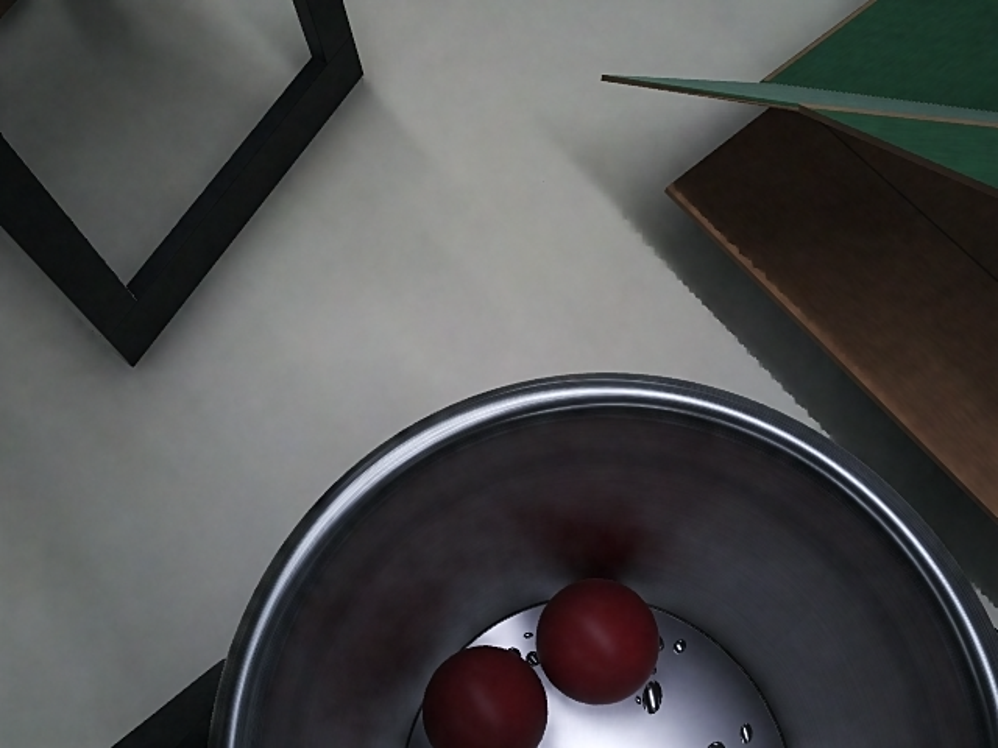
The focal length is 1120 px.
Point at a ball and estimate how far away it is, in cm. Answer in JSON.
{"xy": [576, 633], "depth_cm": 14.6}
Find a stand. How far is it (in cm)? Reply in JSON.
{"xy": [31, 231], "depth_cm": 20.9}
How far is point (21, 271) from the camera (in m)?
0.27
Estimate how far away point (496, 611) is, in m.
0.16
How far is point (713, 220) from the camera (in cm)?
23.5
